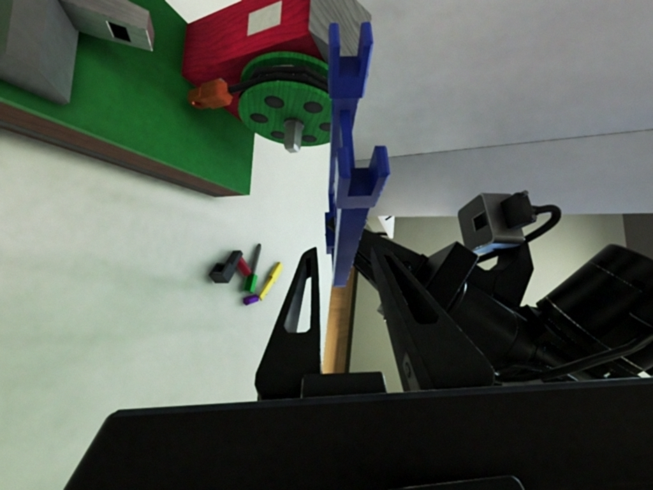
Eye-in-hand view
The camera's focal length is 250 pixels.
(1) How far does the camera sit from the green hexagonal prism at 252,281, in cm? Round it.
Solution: 33 cm
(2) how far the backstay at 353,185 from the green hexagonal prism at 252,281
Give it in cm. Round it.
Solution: 28 cm
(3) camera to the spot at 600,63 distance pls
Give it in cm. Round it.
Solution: 38 cm
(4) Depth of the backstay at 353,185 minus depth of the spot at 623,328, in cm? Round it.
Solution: -5 cm
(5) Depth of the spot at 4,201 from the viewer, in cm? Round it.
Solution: 15 cm
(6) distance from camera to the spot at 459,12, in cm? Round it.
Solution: 33 cm
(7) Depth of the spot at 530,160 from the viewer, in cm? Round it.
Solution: 63 cm
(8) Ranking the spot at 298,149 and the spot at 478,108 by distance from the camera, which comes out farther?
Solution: the spot at 478,108
